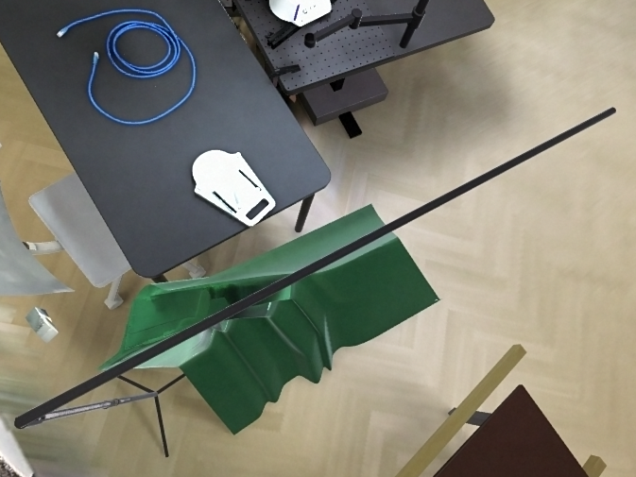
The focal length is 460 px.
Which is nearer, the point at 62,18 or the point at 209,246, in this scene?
the point at 209,246

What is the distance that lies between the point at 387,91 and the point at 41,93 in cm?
160.4

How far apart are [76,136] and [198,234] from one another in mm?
483

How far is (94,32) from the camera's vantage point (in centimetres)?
162.9

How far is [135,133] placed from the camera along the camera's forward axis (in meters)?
1.553

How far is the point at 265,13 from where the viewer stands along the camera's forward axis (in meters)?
1.727

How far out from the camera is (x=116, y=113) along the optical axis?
1.562 metres

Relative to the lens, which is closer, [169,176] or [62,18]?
[169,176]

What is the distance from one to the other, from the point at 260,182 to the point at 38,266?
0.731m

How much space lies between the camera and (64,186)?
1.783 meters

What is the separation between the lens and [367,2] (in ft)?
5.998

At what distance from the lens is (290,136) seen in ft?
5.336

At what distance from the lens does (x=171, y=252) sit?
1465mm

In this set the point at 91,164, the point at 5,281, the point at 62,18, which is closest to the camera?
the point at 5,281

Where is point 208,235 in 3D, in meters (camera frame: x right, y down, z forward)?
(-0.336, -0.010, 1.494)

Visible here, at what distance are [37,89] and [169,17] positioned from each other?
0.488 meters

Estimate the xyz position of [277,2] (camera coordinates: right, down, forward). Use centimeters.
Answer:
(-13.9, -83.1, 164.8)

